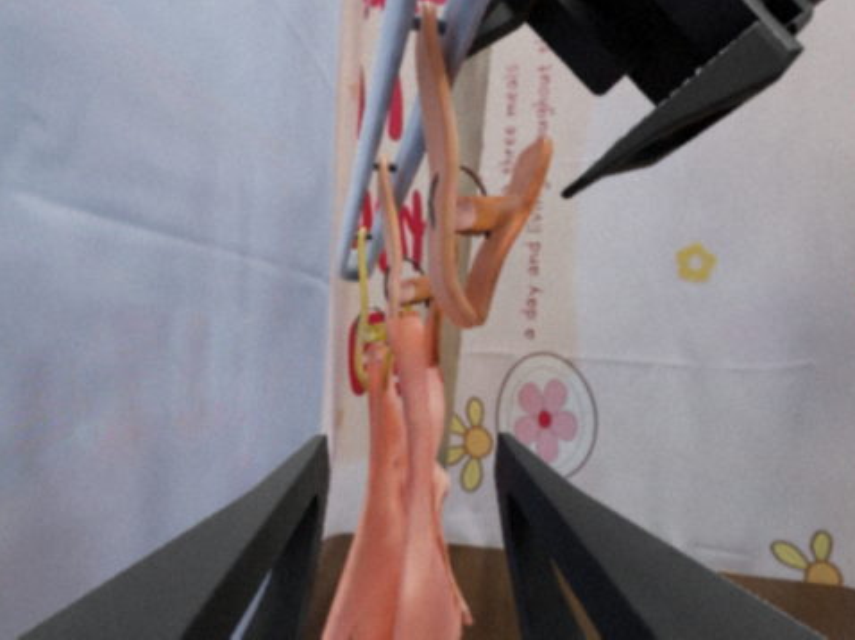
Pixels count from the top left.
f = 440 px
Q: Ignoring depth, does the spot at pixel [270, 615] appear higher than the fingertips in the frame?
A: no
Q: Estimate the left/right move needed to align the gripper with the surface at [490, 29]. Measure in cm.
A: 3.3 cm to the right
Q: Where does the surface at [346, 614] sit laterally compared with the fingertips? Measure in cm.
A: 2.5 cm to the left
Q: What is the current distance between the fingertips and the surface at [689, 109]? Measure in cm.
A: 14.8 cm
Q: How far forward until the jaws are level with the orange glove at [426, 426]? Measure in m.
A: 0.009 m
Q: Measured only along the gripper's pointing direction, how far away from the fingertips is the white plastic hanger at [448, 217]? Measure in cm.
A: 0.8 cm
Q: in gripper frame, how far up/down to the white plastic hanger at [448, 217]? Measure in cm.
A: 5.9 cm up
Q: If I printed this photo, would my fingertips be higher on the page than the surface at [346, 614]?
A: yes
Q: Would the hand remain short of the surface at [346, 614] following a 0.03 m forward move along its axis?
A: no
